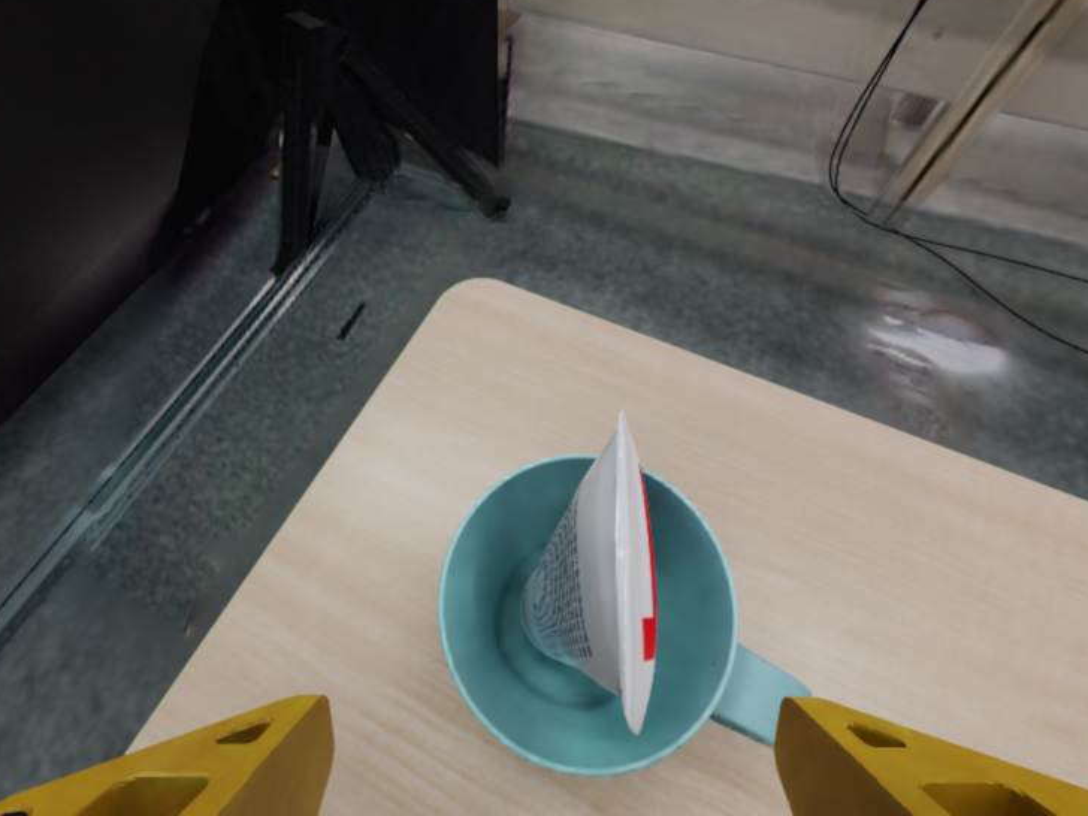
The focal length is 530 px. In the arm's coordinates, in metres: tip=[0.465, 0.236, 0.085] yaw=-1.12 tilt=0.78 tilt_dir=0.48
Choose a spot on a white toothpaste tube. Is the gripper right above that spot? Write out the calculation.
White toothpaste tube: at (604, 598)
Where the gripper would land: (547, 686)
Offset right in the image ~ 0.012 m
Offset up in the image ~ 0.021 m
Image right, in the arm's axes = (cos(yaw), sin(yaw)) = (cos(-1.12), sin(-1.12)) = (0.436, -0.900)
Image up, in the arm's axes = (-sin(yaw), cos(yaw)) = (0.900, 0.436)
Move = offset right * image right + offset up * image up = 0.012 * (0.436, -0.900) + 0.021 * (0.900, 0.436) = (0.024, -0.002) m
Goal = tip + move = (0.465, 0.236) + (0.024, -0.002) = (0.489, 0.234) m
Distance to move = sqrt(0.024**2 + (-0.002)**2) = 0.024 m
Lined up (within 0.02 m)? 0.024 >= 0.02, so no
